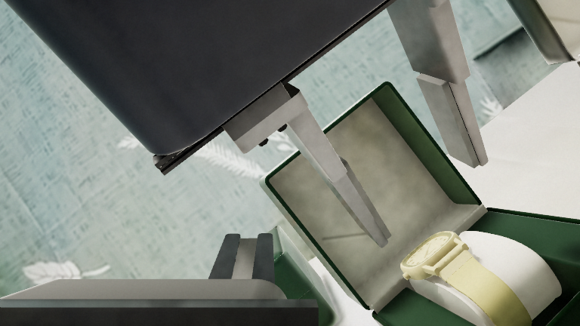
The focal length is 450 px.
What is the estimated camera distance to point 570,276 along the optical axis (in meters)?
0.21

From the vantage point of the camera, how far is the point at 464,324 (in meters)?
0.21

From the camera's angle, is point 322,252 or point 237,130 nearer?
point 237,130

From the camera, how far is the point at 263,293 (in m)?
0.04

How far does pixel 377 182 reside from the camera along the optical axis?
0.31 m

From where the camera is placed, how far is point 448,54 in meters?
0.17

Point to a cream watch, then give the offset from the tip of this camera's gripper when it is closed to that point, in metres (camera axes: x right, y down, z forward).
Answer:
(511, 312), offset (0.113, 0.038, 0.070)

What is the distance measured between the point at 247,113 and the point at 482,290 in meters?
0.14

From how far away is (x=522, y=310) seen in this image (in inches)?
8.07

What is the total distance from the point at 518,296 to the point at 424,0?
0.14m

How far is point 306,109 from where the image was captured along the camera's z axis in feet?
0.50

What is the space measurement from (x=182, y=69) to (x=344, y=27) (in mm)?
52

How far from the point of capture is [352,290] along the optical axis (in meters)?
0.27

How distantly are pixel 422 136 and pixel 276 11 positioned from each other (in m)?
0.19

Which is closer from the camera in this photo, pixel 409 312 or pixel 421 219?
pixel 409 312

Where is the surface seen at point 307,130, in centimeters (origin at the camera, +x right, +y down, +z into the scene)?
(0.6, -1.1, 15.6)

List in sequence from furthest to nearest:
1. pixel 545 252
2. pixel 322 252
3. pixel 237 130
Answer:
pixel 322 252
pixel 545 252
pixel 237 130

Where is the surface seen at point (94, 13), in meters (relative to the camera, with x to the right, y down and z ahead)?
(-0.049, -0.037, 0.111)
